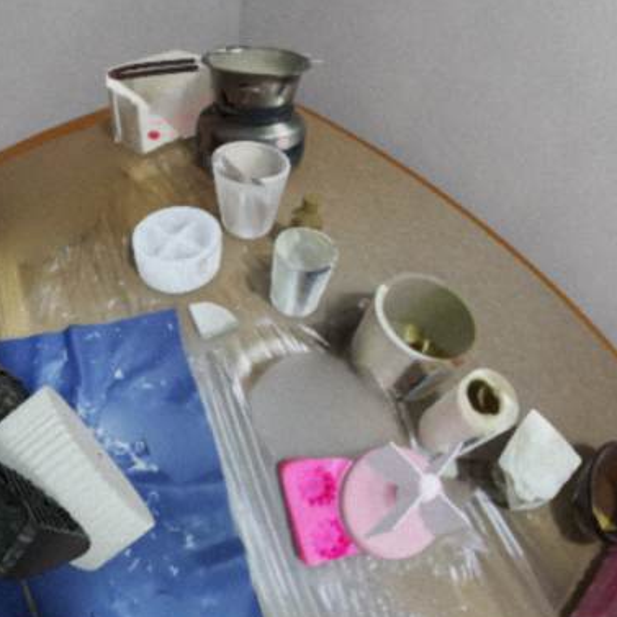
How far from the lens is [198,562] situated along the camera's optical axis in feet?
0.710

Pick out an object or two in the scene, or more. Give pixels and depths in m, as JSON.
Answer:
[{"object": "pink disc translucent fins", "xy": [377, 490], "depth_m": 0.251}, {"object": "translucent glass container", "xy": [310, 257], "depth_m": 0.360}, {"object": "metal pot", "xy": [262, 89], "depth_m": 0.387}, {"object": "white round mold", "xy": [162, 243], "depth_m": 0.364}, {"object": "olive-green pot", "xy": [419, 359], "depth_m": 0.274}]

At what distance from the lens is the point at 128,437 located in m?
0.263

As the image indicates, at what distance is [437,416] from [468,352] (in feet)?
0.189

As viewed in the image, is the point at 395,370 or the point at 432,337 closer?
the point at 395,370

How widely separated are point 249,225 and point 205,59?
0.228 meters

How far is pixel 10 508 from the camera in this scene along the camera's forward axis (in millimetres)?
70

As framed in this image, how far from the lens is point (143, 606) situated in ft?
0.615

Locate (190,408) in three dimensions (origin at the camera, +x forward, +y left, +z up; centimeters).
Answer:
(28.9, 9.6, -8.2)

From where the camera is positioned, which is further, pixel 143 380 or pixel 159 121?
pixel 159 121

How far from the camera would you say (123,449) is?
0.841ft

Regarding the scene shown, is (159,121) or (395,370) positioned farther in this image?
(159,121)

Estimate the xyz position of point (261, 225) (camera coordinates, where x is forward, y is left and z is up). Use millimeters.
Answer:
(403, 51, 92)

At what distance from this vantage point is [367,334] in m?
0.310

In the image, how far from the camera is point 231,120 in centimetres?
43.2

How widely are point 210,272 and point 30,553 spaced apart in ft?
1.025

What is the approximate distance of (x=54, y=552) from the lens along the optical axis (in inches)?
3.36

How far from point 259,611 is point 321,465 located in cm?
12.3
